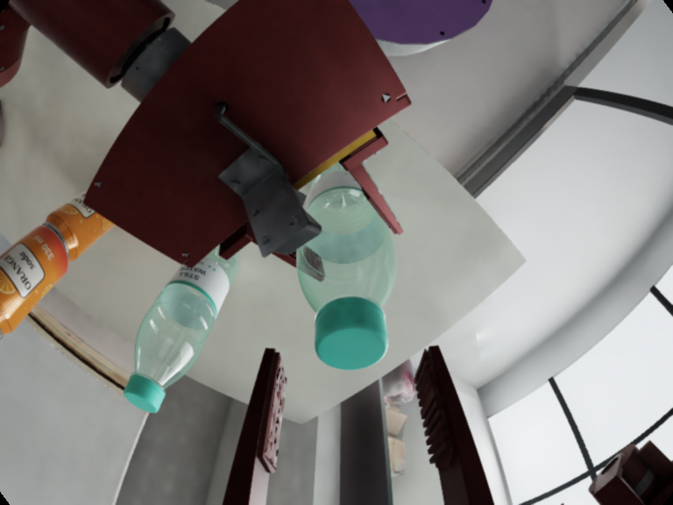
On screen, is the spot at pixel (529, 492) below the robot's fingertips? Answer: Yes.
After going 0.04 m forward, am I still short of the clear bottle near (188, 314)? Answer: Yes.
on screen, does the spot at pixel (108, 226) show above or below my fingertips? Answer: Above.
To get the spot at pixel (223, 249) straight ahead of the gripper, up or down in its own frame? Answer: Up.
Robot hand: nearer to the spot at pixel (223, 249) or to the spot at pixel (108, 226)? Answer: The spot at pixel (223, 249).
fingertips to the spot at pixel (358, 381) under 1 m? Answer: Yes.
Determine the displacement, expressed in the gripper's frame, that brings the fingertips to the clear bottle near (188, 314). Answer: Left 0.138 m, then down 0.067 m, then forward 0.095 m.
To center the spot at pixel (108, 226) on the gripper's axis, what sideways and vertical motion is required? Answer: Left 0.295 m, then down 0.019 m.
